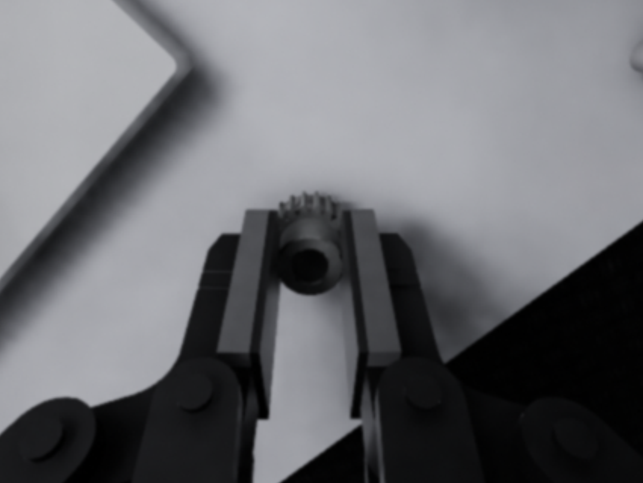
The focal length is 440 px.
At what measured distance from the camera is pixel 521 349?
0.147 meters

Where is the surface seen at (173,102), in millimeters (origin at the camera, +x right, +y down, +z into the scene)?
(-37, -35, 104)

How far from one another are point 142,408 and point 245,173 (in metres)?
0.064

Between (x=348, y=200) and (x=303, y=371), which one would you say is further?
(x=303, y=371)

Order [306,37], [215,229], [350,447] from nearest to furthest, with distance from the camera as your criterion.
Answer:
[306,37] → [215,229] → [350,447]

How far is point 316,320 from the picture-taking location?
0.133 meters

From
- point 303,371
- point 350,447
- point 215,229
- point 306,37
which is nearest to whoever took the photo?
point 306,37

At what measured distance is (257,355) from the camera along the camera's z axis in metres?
0.068

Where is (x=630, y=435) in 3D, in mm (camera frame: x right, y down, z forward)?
(110, 69, 165)

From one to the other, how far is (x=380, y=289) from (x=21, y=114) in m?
0.085

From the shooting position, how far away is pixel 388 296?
7.6cm

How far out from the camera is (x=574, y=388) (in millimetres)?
155

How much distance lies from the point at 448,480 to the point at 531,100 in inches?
3.52

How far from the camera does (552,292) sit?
0.453ft

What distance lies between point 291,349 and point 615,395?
4.46 inches

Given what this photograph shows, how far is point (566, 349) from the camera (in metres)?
0.148

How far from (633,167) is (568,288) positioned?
4.1cm

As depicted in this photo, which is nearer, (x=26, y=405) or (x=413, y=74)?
(x=413, y=74)

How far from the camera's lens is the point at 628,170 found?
11.5cm

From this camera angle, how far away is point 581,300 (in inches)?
5.49

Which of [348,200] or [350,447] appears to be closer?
[348,200]

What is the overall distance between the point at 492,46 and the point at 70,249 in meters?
0.123

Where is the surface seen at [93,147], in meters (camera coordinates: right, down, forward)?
(-0.051, -0.021, 0.095)
